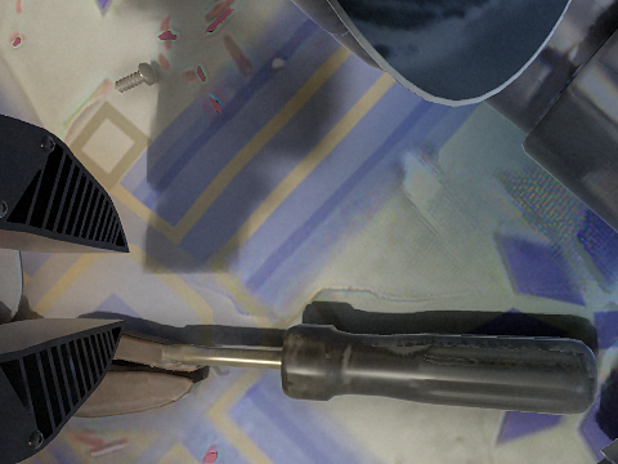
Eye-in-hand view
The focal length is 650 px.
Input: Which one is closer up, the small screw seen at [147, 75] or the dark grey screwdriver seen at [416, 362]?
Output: the dark grey screwdriver
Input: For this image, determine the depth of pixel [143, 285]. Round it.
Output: approx. 23 cm
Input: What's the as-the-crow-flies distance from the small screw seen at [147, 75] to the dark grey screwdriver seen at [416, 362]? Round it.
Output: approx. 13 cm
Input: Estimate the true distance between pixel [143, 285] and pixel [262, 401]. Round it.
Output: approx. 6 cm
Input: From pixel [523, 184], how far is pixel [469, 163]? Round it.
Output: approx. 2 cm
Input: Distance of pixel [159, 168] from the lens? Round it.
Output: approx. 23 cm
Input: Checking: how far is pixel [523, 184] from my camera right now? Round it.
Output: approx. 21 cm
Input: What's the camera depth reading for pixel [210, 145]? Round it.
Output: approx. 23 cm
